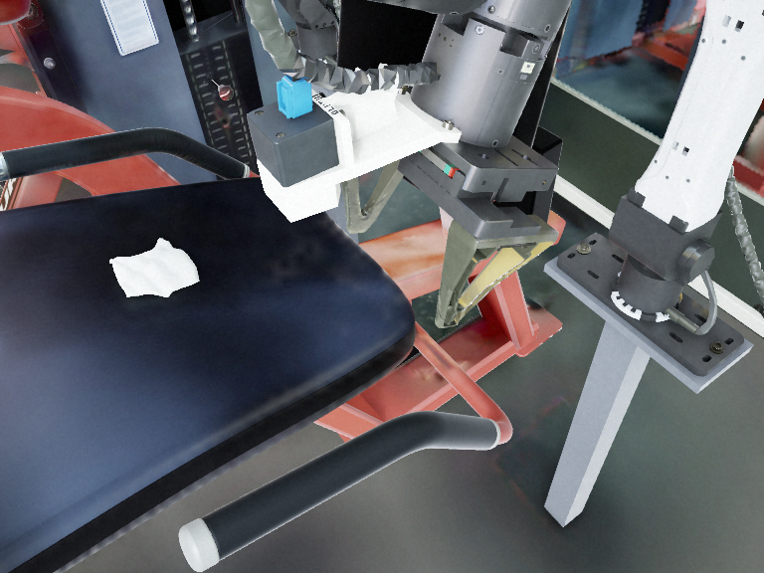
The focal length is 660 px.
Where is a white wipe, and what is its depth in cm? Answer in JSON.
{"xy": [154, 275], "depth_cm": 71.5}
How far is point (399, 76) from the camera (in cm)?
29.7
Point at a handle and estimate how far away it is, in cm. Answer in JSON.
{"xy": [246, 525], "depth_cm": 50.5}
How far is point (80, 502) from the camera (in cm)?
52.4
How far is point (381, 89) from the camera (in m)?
0.292
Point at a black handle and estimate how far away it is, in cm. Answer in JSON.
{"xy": [119, 144], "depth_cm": 89.6}
